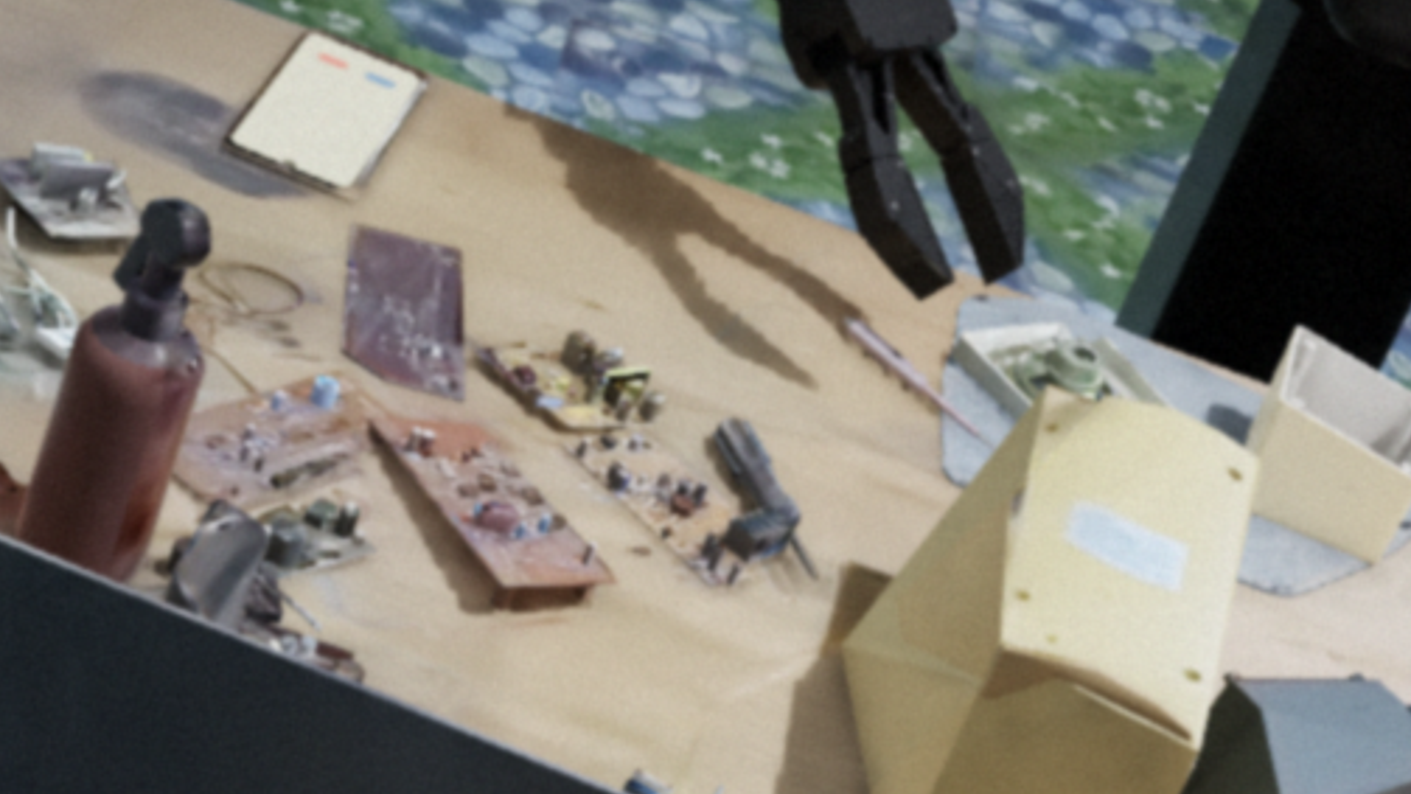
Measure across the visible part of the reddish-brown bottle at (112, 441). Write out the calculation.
Actual size ≈ 6.1 cm
Edge pixels: (47, 422), (176, 461)
Size in pixels = √((176 - 47)² + (461 - 422)²) = 135 px
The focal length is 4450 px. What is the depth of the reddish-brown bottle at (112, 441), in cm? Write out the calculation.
Distance from the camera = focal length · actual size / size in pixels = 4450 · 6.1 / 135 = 201.1 cm
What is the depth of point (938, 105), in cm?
241.9
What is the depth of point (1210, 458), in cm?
219.7
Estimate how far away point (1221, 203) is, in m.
2.872
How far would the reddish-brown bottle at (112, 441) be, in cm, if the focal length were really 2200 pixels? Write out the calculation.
Distance from the camera = focal length · actual size / size in pixels = 2200 · 6.1 / 135 = 99.4 cm
